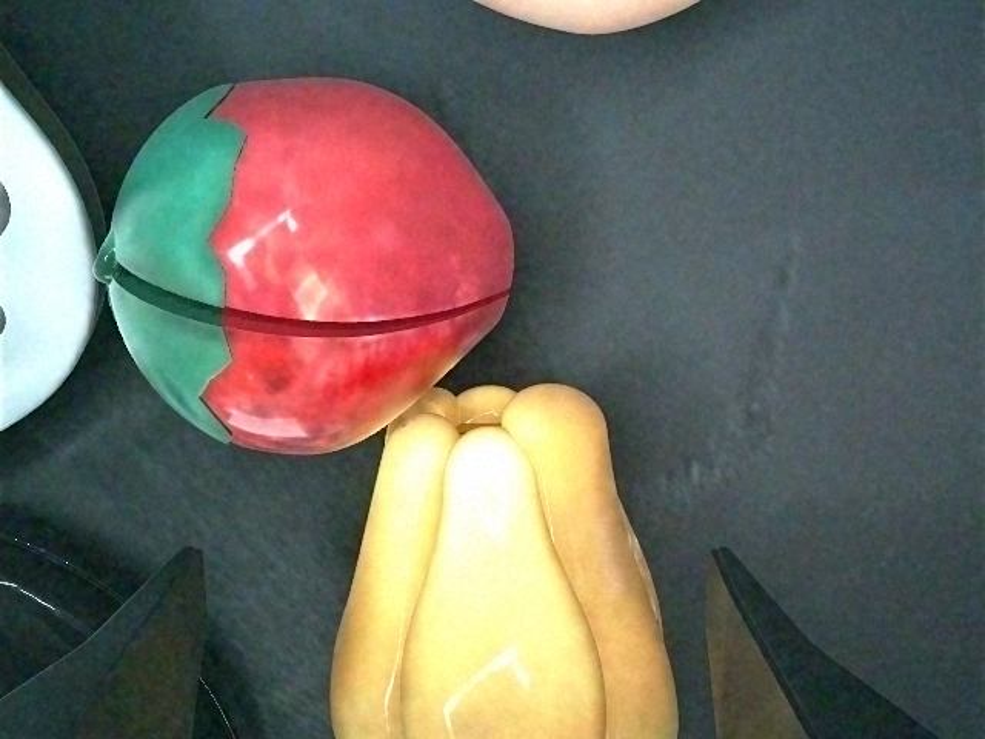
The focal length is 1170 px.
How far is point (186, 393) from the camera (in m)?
0.139
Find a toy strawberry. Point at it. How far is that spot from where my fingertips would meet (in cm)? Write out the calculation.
Where the fingertips would meet: at (456, 585), depth ~ 16.8 cm
Toy strawberry: at (274, 213), depth ~ 12.9 cm
Forward = object depth - fingertip depth = 12.9 - 16.8 = -3.9 cm
Right of the fingertips ~ -1.9 cm
Down from the fingertips ~ -4.8 cm
Distance = sqrt(forward**2 + right**2 + down**2) = sqrt((-3.9)**2 + (-1.9)**2 + (-4.8)**2) = 6.5 cm
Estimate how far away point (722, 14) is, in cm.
16.5
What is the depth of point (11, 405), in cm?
16.1
